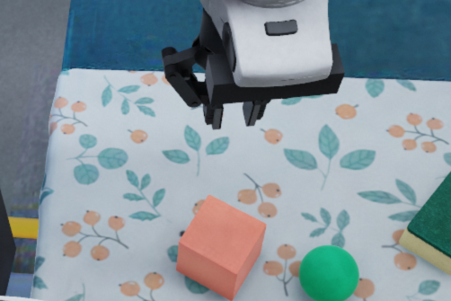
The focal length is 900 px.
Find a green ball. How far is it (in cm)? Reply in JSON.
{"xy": [331, 282], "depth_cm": 92.5}
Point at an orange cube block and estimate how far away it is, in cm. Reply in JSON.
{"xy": [224, 240], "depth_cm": 94.0}
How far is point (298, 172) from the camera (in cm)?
106.2
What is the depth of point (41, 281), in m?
0.994
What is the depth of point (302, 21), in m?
0.590
